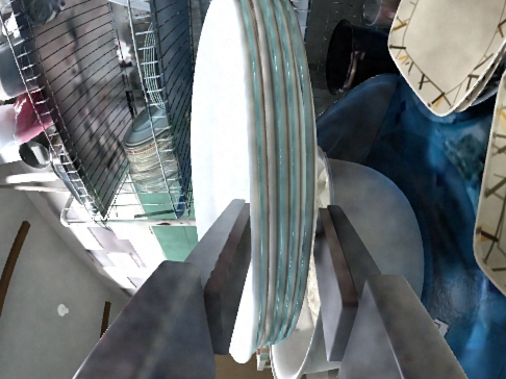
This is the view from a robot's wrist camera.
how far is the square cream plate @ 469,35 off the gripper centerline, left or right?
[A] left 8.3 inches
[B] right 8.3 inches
[B]
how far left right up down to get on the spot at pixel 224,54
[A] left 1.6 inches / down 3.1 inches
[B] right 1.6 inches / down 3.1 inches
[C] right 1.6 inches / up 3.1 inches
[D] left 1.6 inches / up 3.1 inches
[D]
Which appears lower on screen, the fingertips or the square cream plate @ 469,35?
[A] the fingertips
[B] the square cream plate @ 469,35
[A]
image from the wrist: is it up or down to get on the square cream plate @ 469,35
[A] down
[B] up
[B]
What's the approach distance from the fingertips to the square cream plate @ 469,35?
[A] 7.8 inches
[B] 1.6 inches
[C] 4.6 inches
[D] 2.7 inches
[A]
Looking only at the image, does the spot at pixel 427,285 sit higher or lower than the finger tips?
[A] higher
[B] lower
[B]
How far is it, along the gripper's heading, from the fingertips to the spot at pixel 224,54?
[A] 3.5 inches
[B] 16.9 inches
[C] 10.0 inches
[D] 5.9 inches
[A]
